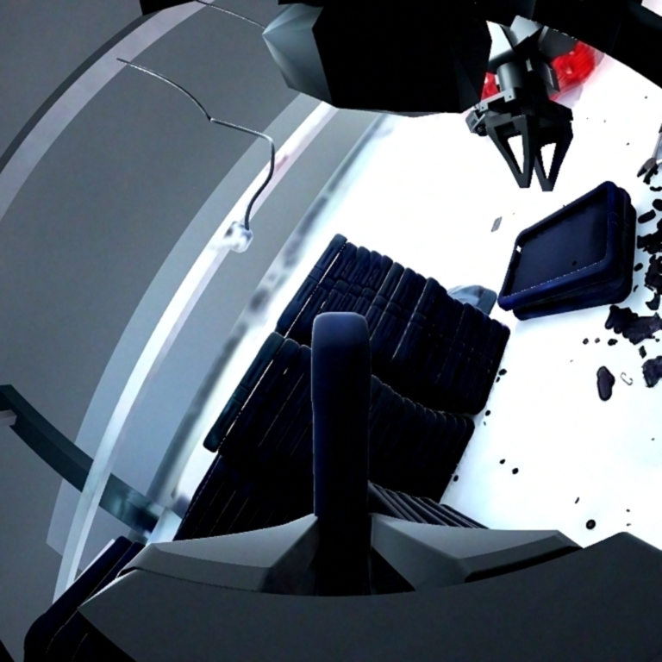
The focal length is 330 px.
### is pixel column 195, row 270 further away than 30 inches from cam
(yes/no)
no

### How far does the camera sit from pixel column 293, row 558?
0.044 metres

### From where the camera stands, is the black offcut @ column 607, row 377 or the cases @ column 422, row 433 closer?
the black offcut

